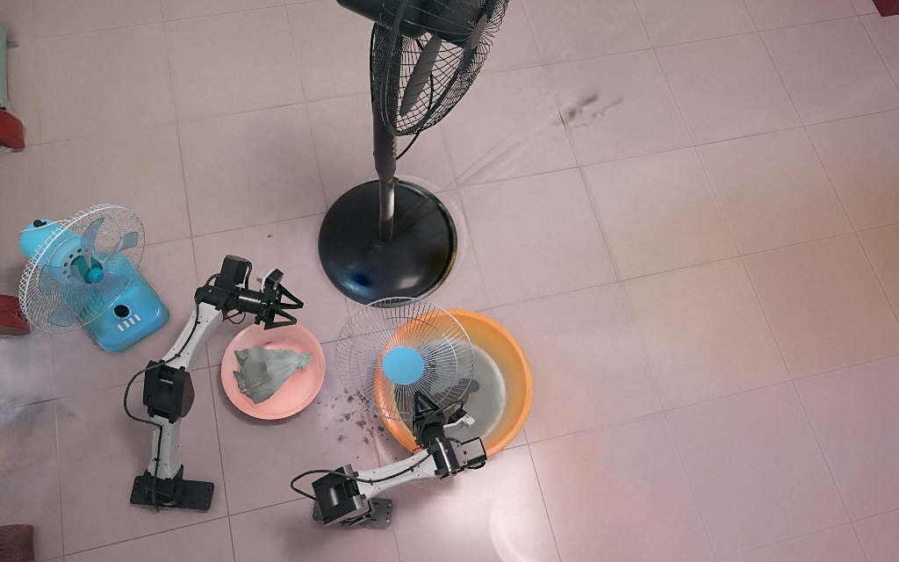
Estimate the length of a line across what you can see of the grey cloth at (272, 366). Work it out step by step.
Real span ≈ 13.2 cm
Opposite edges: (269, 398), (274, 349)
Apparent span = √((274 − 269)² + (398 − 349)²) = 49 px
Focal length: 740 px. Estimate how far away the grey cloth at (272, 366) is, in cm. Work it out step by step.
Depth = focal length × real span / apparent span = 740 × 13.2 / 49 = 199.3 cm
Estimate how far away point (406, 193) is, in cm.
220.8
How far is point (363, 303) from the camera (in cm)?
211.5
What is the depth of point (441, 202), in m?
2.231
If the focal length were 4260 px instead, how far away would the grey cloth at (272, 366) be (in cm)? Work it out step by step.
Depth = focal length × real span / apparent span = 4260 × 13.2 / 49 = 1147.6 cm
